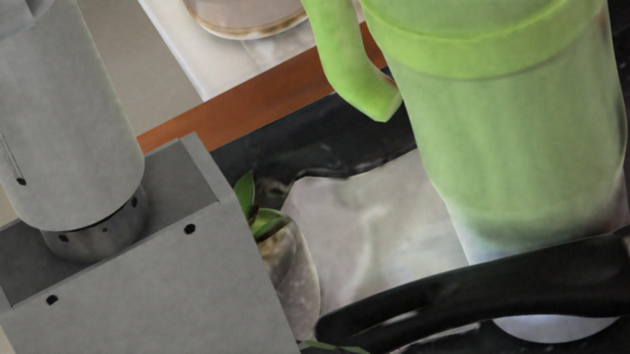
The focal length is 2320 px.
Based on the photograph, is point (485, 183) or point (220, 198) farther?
point (485, 183)

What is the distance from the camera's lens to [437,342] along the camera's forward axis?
44.61 inches

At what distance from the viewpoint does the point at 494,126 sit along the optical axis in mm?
991

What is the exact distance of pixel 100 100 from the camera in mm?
734

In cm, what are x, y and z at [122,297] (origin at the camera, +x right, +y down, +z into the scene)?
(-6.5, 4.1, 78.3)

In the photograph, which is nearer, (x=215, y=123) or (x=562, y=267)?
(x=562, y=267)

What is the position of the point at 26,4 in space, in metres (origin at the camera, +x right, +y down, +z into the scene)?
(-0.087, -0.052, 0.699)

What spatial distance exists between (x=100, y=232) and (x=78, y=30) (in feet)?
0.256

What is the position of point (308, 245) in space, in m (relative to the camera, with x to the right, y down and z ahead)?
(-0.003, 0.035, 1.194)

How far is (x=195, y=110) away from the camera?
4.348 feet

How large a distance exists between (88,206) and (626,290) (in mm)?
347

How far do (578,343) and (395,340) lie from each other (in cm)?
13.0

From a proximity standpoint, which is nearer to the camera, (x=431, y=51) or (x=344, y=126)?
(x=431, y=51)

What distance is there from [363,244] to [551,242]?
14.9 cm

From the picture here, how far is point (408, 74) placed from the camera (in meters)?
0.989

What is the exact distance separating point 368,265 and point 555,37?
24.9 centimetres

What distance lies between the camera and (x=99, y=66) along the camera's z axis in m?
0.734

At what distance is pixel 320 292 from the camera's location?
1.174 meters

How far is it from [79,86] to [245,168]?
19.92 inches

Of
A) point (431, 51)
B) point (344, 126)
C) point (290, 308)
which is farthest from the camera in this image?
point (344, 126)

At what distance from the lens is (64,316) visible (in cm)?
77.7

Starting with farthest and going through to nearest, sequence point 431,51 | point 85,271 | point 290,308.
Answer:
point 290,308 → point 431,51 → point 85,271

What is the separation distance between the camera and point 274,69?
133.2cm
